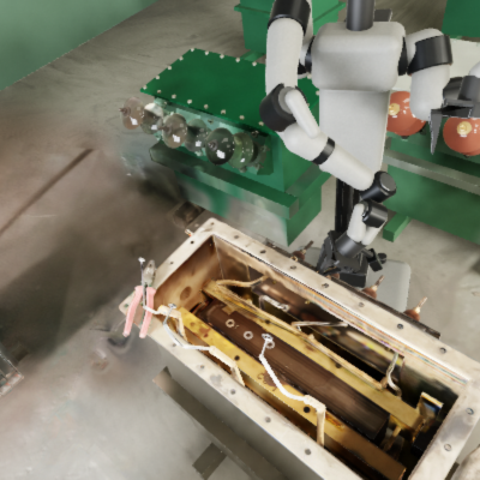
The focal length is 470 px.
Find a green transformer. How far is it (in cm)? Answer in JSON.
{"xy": [199, 120], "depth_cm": 191.4}
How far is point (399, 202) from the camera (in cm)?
223.8
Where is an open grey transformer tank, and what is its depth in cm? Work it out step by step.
Position in the image: (343, 401)
Edges: (158, 348), (456, 348)
Size in pixels = 456 - 158 = 298 px
True size ≈ 62.6 cm
Depth = focal length · true size / size in pixels = 470 · 62.6 / 298 = 98.7 cm
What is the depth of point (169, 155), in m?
2.323
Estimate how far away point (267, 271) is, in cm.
120.0
